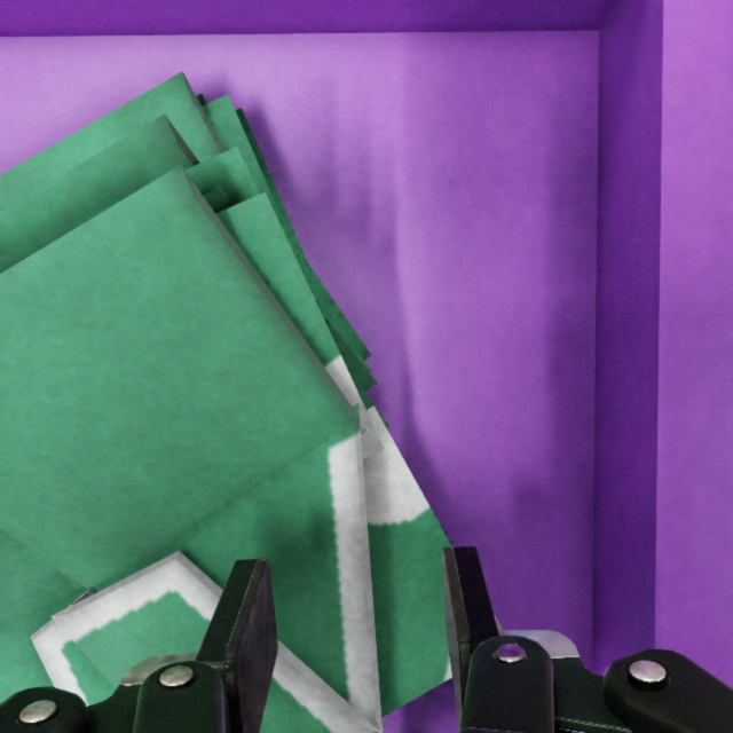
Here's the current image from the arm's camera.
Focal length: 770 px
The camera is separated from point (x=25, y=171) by 8.4 inches.
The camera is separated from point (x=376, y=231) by 9.2 inches.
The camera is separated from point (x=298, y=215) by 9.2 inches.
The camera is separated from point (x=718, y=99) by 6.9 inches.
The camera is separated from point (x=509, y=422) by 9.2 inches.
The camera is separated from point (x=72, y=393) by 6.4 inches.
